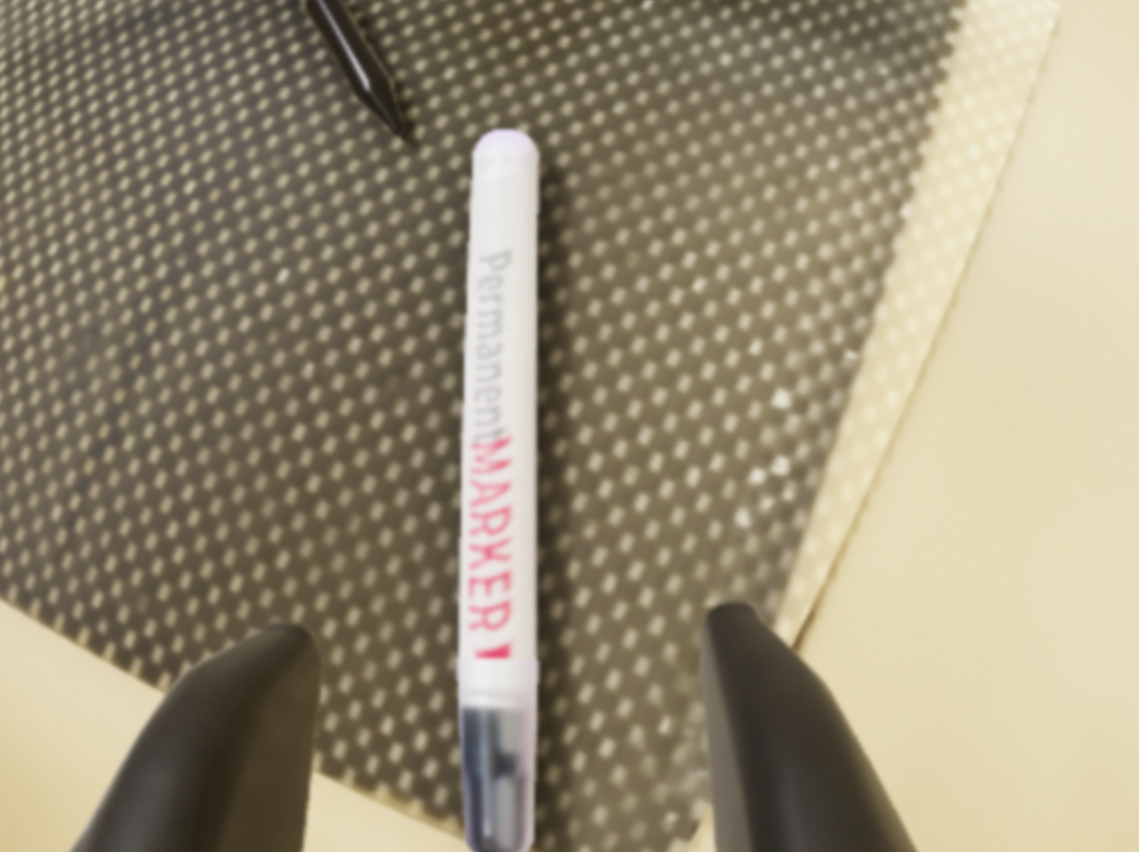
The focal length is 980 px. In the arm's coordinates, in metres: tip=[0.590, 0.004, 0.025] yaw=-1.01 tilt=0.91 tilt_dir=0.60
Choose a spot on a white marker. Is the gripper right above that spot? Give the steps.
White marker: pixel (496, 276)
Spot straight below the gripper: (577, 635)
Gap right in the picture ~ -0.017 m
Gap up in the picture ~ 0.074 m
Picture right, in the arm's axes = (cos(yaw), sin(yaw)) = (cos(-1.01), sin(-1.01)) = (0.532, -0.847)
Picture up, in the arm's axes = (-sin(yaw), cos(yaw)) = (0.847, 0.532)
Move = gap right * picture right + gap up * picture up = -0.017 * (0.532, -0.847) + 0.074 * (0.847, 0.532) = (0.054, 0.054) m
Target = tip + move = (0.590, 0.004) + (0.054, 0.054) = (0.644, 0.058) m
Length of the move = sqrt(0.054**2 + 0.054**2) = 0.076 m
Lined up (within 0.02 m)? 0.076 >= 0.02, so no
